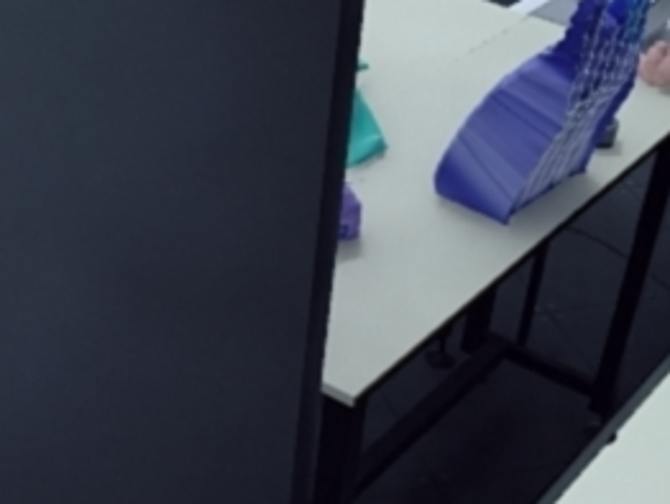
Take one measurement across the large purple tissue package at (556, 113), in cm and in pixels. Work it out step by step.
True size ≈ 35.6 cm
Edge pixels: (467, 207), (646, 19)
Size in pixels = √((646 - 467)² + (207 - 19)²) = 260 px
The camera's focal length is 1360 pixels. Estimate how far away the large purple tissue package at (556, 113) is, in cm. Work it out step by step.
Distance from the camera = focal length · true size / size in pixels = 1360 · 35.6 / 260 = 186.2 cm
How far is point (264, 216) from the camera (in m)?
1.330
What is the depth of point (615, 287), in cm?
332.8
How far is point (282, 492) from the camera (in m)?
1.578
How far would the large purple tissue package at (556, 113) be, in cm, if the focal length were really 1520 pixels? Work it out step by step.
Distance from the camera = focal length · true size / size in pixels = 1520 · 35.6 / 260 = 208.1 cm
